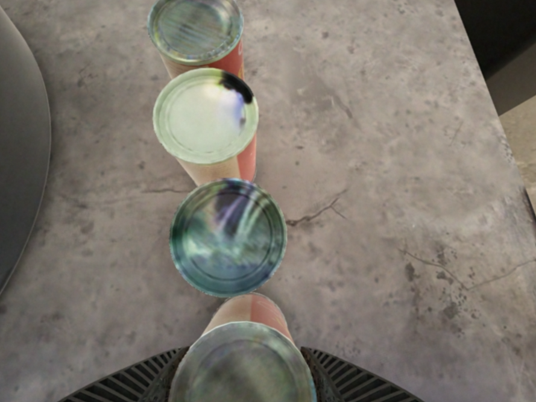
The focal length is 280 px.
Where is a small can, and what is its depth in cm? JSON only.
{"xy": [238, 224], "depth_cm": 12.7}
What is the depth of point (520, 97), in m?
0.448
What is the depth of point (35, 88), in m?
0.212
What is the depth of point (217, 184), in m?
0.132
